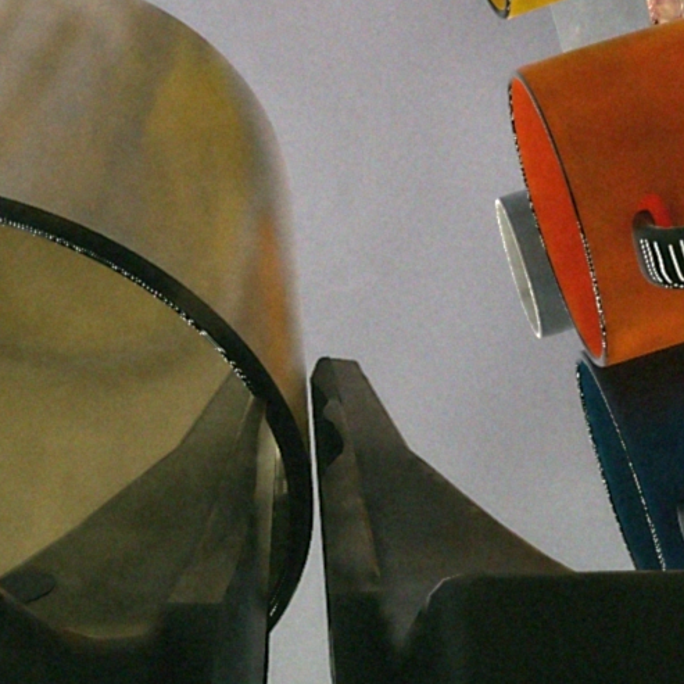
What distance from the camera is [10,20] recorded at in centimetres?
14.5

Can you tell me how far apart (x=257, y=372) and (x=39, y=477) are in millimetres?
91

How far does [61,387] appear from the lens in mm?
211

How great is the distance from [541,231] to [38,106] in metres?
0.25

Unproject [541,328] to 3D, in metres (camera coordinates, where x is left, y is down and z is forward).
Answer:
(-0.090, -0.006, 0.481)

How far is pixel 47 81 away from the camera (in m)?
0.13

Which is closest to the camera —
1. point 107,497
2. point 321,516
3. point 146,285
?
point 146,285

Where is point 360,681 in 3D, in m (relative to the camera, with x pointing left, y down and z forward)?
(-0.001, 0.022, 0.069)

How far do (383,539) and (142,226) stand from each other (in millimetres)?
46

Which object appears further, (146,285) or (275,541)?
(275,541)

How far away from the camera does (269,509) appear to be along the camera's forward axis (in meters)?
0.14

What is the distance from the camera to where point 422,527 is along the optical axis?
88 millimetres

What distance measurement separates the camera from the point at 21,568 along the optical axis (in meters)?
0.08

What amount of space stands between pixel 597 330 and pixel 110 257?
0.788 ft

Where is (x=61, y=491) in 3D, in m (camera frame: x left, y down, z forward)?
(0.050, 0.026, 0.190)

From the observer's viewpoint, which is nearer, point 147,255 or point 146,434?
point 147,255

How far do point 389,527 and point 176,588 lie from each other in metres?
0.02

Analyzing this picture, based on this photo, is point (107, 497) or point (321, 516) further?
point (107, 497)

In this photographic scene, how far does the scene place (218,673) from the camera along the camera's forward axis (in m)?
0.07

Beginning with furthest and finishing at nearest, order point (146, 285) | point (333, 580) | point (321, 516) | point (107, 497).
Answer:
point (107, 497)
point (321, 516)
point (146, 285)
point (333, 580)

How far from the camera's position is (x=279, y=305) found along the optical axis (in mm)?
134

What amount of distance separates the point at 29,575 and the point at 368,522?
1.06 inches

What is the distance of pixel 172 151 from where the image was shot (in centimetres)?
13.2
